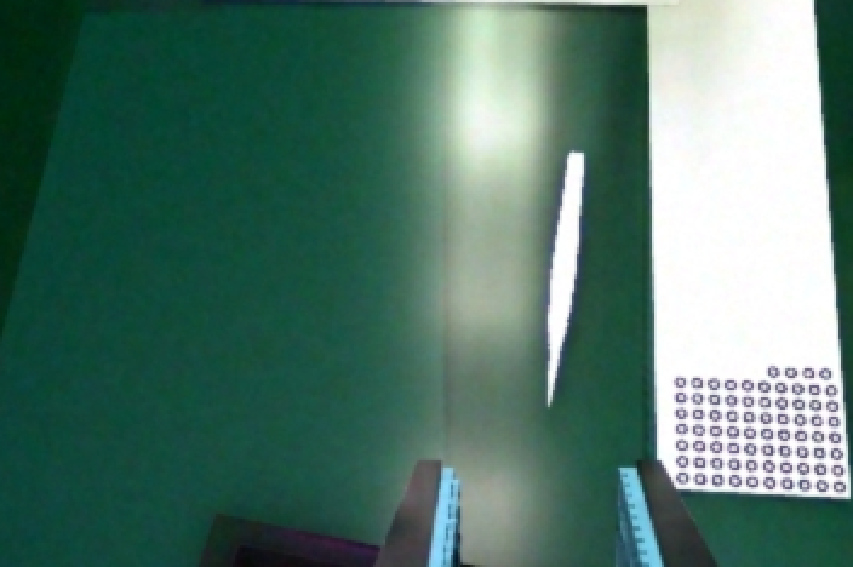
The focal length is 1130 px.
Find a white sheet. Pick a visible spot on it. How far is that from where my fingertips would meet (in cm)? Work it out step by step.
Where the fingertips would meet: pixel (539, 526), depth ≈ 20.6 cm
White sheet: pixel (725, 32), depth ≈ 52.0 cm
Ahead = object depth - fingertip depth = 52.0 - 20.6 = 31.4 cm
Right of the fingertips ≈ 9.4 cm
Down from the fingertips ≈ -20.3 cm
Distance = √(ahead² + right² + down²) = √(31.4² + 9.4² + (-20.3)²) = 38.6 cm
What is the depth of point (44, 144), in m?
0.493
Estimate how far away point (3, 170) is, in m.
0.487
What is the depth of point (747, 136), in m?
0.496
